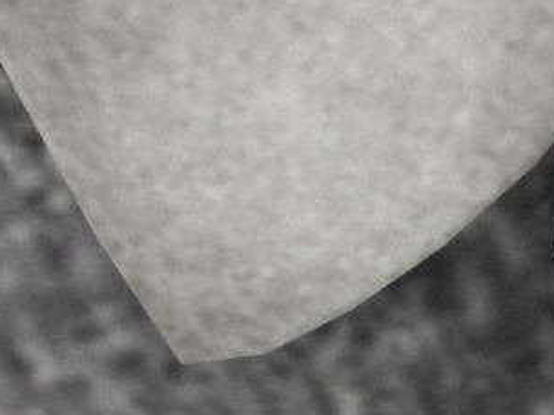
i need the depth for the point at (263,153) 7.4 centimetres.
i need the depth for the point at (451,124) 7.2 centimetres.
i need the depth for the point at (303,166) 7.4 centimetres.
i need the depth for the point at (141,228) 7.7 centimetres.
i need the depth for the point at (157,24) 7.1 centimetres.
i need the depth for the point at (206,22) 7.1 centimetres.
